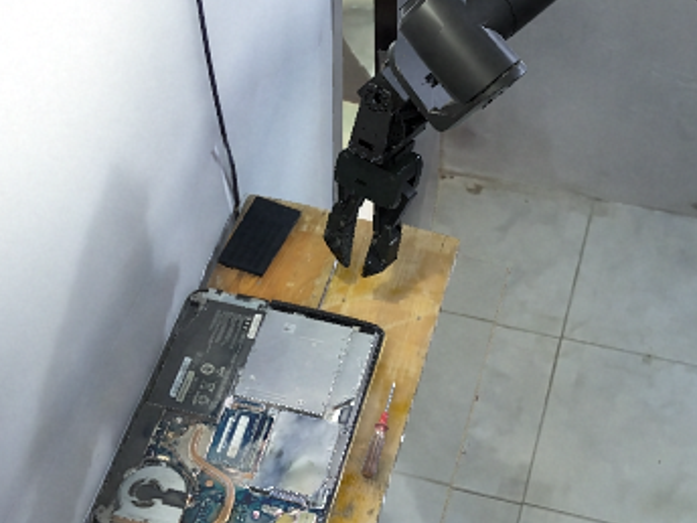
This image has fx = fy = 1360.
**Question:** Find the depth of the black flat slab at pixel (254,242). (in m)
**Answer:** 1.66m.

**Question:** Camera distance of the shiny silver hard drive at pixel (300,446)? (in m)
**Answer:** 1.45m.

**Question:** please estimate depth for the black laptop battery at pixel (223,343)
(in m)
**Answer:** 1.54m.

